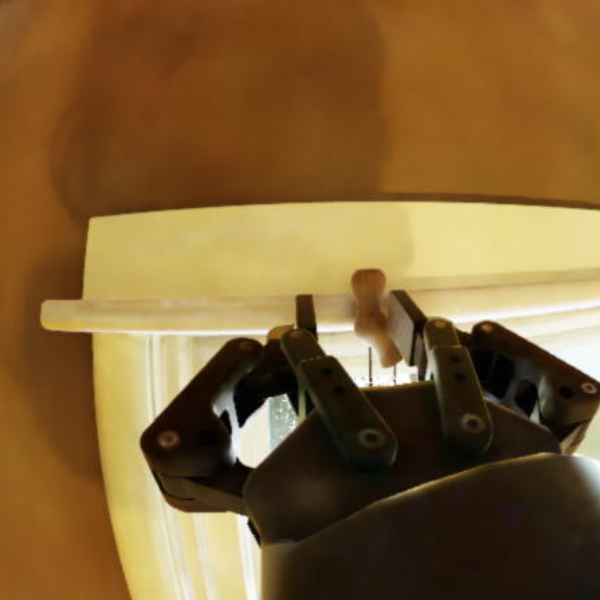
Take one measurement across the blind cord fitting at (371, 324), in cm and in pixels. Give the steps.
Physical size ≈ 1.8 cm
Endpoints: (353, 328), (387, 321)
Apparent size = √((387 − 353)² + (328 − 321)²) = 35 px
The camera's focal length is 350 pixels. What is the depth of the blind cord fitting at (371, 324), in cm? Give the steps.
Distance from the camera = focal length × physical size ÷ apparent size = 350 × 1.8 ÷ 35 = 18.0 cm
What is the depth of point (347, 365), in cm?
32.6
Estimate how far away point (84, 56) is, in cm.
27.6
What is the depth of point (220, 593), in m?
0.223
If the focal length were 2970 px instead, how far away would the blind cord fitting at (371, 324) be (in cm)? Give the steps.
Distance from the camera = focal length × physical size ÷ apparent size = 2970 × 1.8 ÷ 35 = 152.7 cm
